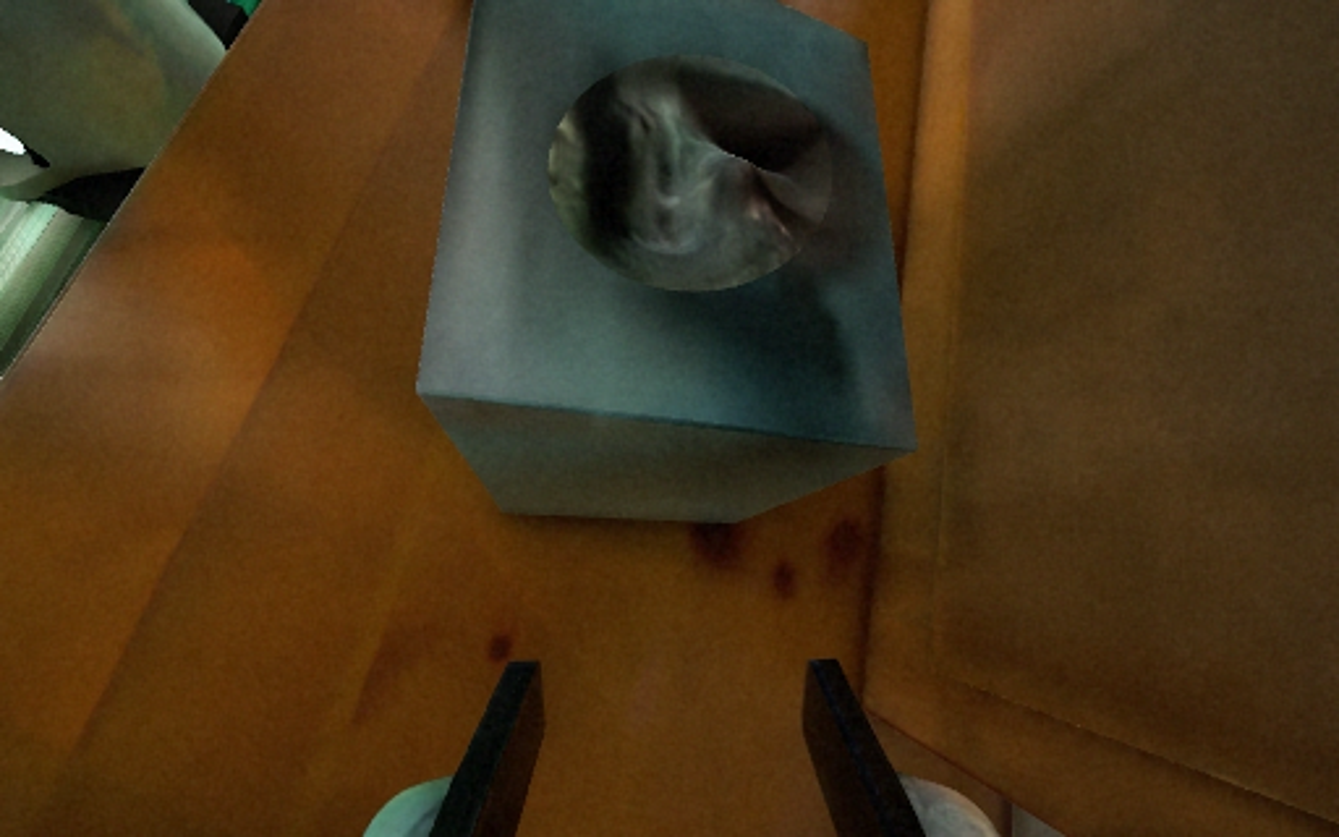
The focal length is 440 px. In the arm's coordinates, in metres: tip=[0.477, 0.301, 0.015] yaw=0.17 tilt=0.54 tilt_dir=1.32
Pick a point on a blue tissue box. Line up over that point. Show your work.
Blue tissue box: at (665, 147)
Spot straight below the gripper: (619, 604)
Gap right in the image ≈ -0.009 m (measured in the arm's xy plane; from this camera angle, the point appears right of the landing spot)
Gap up in the image ≈ 0.131 m
Image right, in the arm's axes = (cos(yaw), sin(yaw)) = (cos(0.17), sin(0.17)) = (0.986, 0.169)
Image up, in the arm's axes = (-sin(yaw), cos(yaw)) = (-0.169, 0.986)
Move = gap right * image right + gap up * image up = -0.009 * (0.986, 0.169) + 0.131 * (-0.169, 0.986) = (-0.031, 0.128) m
Goal = tip + move = (0.477, 0.301) + (-0.031, 0.128) = (0.446, 0.429) m
Length of the move = sqrt((-0.031)^2 + 0.128^2) = 0.132 m
Lined up before the move (within 0.02 m)? 0.132 >= 0.02, so no
